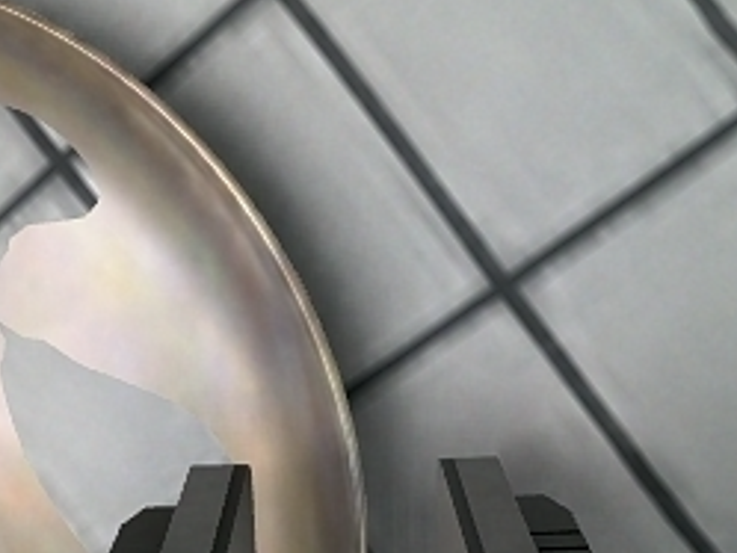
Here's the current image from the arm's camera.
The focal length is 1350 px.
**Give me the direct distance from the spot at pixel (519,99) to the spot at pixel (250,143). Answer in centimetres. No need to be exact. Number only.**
4

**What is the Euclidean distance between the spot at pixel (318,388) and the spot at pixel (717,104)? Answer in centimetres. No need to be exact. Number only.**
6

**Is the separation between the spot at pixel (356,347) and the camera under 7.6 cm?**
no

